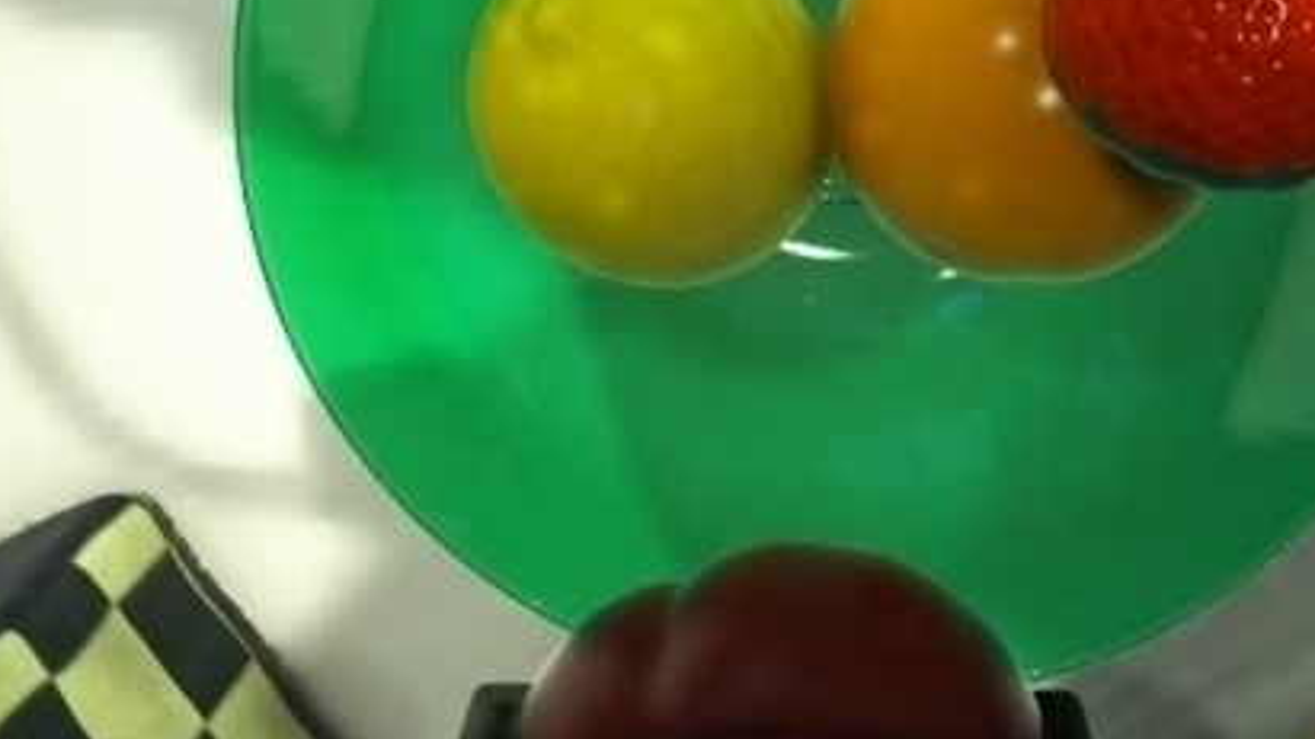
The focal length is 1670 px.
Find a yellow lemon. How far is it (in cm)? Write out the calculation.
Position in the image: (625, 116)
Edges: (467, 102), (827, 102)
Apparent size = 827 − 467 = 360 px
Real size ≈ 5.1 cm
Distance from the camera = focal length × real size / apparent size = 1670 × 5.1 / 360 = 23.7 cm
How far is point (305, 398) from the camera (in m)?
0.31
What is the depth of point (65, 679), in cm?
26.9
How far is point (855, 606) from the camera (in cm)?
15.7
